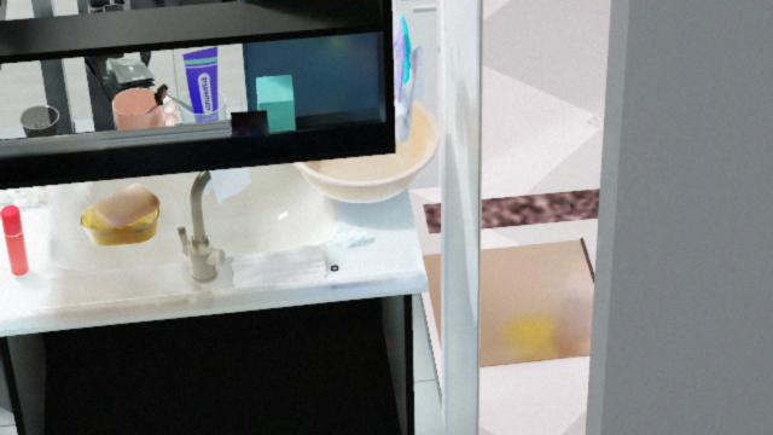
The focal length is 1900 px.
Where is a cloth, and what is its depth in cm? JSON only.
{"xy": [246, 268], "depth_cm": 352.0}
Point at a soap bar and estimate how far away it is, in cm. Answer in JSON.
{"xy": [109, 208], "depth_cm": 334.0}
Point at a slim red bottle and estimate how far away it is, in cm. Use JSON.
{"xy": [16, 248], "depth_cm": 348.0}
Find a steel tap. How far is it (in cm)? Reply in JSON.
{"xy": [201, 250], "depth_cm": 346.3}
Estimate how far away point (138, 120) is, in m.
3.21
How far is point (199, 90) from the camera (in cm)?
321.1
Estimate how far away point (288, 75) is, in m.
3.27
